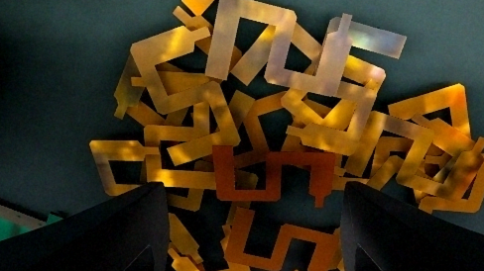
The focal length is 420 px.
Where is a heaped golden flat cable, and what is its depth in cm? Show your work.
Pixel: (172, 40)
Endpoints: (154, 105), (217, 82)
Span in the image = √((217 - 154)² + (105 - 82)²) = 67 px
True span ≈ 1.5 cm
Depth = focal length · true span / span in the image = 420 · 1.5 / 67 = 9.4 cm
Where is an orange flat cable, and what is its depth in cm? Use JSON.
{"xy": [318, 173], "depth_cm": 9.9}
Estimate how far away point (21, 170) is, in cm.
10.6
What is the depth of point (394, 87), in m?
0.10
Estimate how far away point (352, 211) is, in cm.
8.2
